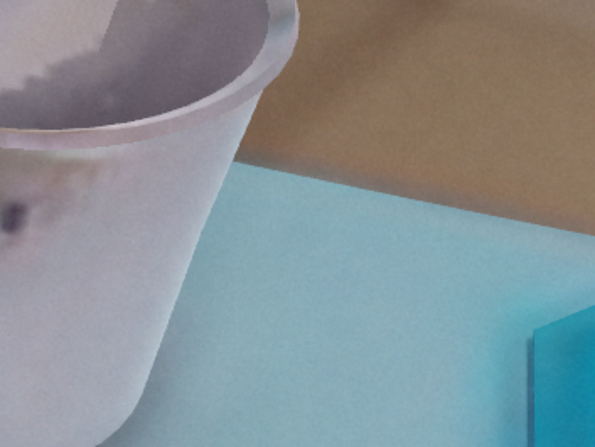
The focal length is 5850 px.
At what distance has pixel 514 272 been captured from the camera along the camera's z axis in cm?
62.6

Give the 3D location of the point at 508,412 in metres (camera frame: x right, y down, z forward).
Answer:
(0.022, 0.020, 0.610)

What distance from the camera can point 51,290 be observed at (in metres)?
0.57

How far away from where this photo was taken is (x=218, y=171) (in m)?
0.58

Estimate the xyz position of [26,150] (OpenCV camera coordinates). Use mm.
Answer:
(-26, -7, 560)

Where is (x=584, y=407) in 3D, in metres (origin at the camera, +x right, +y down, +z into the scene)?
(0.030, 0.019, 0.609)

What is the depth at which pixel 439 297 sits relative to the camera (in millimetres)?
622

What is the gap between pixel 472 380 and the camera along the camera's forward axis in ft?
2.01

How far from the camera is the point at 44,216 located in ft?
1.86

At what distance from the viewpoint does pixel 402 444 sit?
1.987ft

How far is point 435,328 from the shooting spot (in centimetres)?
61.9

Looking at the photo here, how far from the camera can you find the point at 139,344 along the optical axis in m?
0.59
